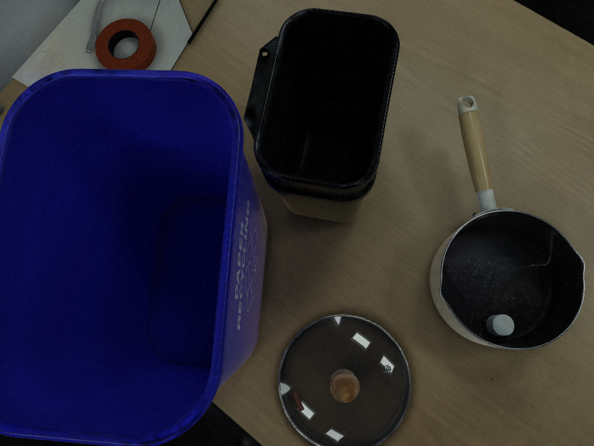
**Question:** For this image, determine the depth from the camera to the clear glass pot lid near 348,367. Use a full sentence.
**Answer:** The depth at the clear glass pot lid near 348,367 is 59.0 cm.

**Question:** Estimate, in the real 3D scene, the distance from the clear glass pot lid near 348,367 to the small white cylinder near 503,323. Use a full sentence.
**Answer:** Taking depth into account, the clear glass pot lid near 348,367 and the small white cylinder near 503,323 are 20.0 cm apart.

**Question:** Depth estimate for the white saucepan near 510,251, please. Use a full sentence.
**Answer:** As far as I can tell, the white saucepan near 510,251 is 62.7 cm from the camera.

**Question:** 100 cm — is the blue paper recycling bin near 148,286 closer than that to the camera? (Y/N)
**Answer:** Y

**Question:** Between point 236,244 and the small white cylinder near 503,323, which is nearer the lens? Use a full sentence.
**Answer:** In the comparison between the small white cylinder near 503,323 and point 236,244, the closer to the camera is point 236,244.

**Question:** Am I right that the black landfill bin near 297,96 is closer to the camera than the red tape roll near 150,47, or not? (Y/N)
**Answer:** Y

